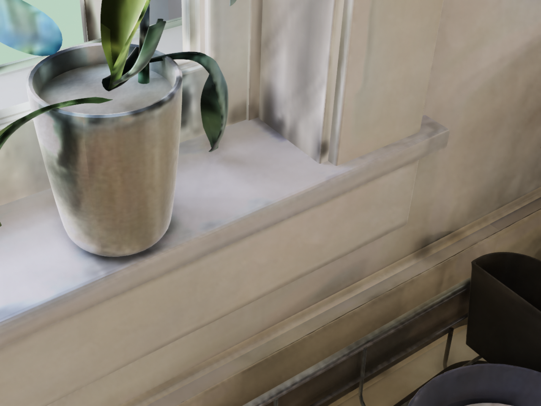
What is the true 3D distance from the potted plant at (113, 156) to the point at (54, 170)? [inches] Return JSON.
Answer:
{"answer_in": 1.7}
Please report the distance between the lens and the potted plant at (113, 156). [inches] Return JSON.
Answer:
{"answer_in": 17.7}
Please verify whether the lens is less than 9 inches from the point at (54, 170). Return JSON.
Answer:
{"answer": false}
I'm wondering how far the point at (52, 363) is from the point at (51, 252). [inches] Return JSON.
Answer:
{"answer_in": 2.8}
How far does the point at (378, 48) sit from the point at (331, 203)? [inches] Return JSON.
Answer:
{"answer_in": 4.9}
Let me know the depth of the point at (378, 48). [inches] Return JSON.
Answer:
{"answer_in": 22.0}
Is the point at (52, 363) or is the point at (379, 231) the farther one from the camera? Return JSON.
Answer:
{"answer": "point at (379, 231)"}
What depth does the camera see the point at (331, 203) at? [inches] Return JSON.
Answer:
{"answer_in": 24.3}
